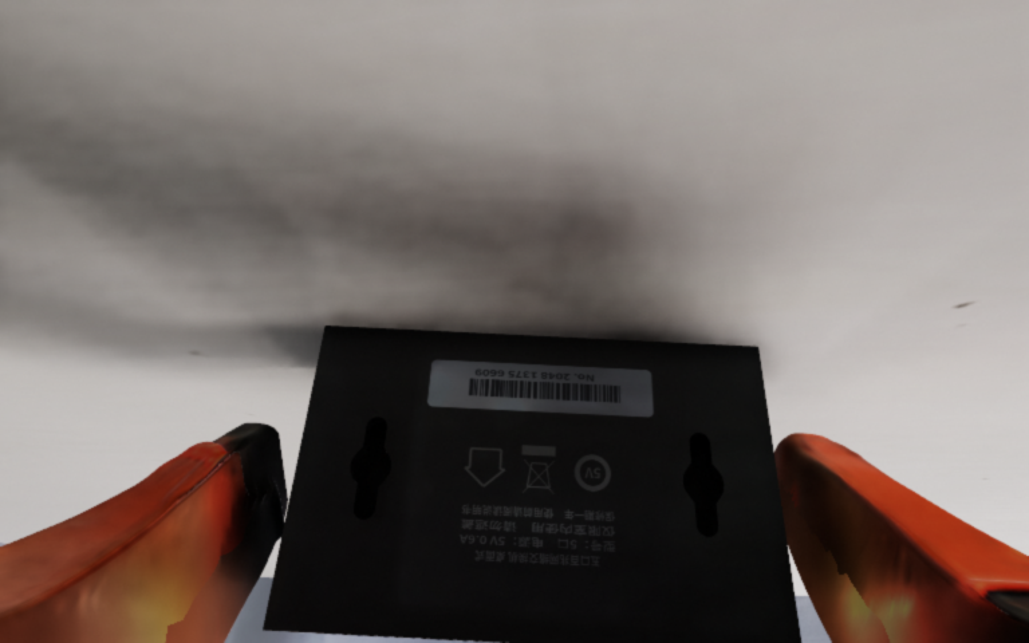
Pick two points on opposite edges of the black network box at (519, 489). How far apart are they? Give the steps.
True span ≈ 8.2 cm
Edge pixels: (293, 478), (780, 502)
Apparent span = √((780 - 293)² + (502 - 478)²) = 488 px
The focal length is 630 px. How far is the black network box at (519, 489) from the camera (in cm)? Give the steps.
Distance = focal length × true span / apparent span = 630 × 8.2 / 488 = 10.6 cm
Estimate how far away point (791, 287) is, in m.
0.101
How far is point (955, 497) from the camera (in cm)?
21.9
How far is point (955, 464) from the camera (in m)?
0.183
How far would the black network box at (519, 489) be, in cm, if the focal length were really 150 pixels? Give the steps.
Distance = focal length × true span / apparent span = 150 × 8.2 / 488 = 2.5 cm
